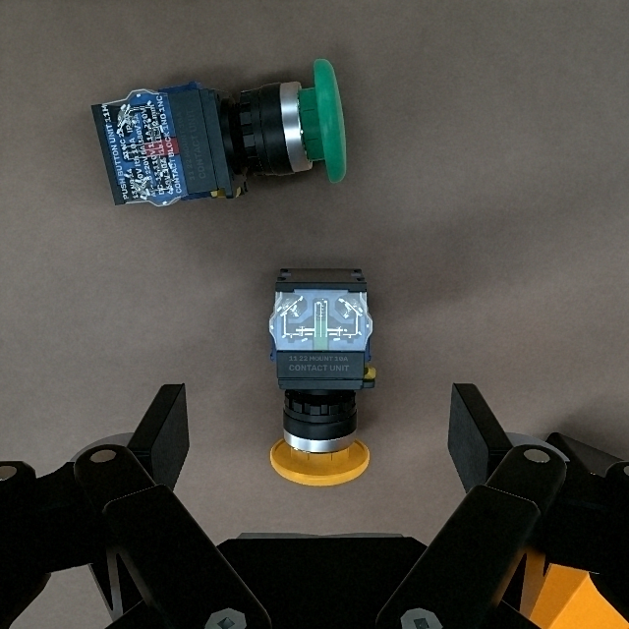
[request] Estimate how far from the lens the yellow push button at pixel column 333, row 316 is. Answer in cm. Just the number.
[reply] 20.9
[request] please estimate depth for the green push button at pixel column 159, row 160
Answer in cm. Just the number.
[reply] 19.2
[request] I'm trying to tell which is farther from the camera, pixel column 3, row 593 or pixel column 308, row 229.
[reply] pixel column 308, row 229
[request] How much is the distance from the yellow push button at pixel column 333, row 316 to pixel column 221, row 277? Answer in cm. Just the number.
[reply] 5.4
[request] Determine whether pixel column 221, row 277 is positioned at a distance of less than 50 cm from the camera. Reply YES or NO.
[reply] YES.
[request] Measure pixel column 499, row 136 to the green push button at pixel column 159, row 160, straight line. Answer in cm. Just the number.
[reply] 12.4
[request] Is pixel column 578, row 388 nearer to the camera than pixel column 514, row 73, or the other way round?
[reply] pixel column 514, row 73
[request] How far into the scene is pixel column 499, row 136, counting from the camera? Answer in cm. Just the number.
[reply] 21.9
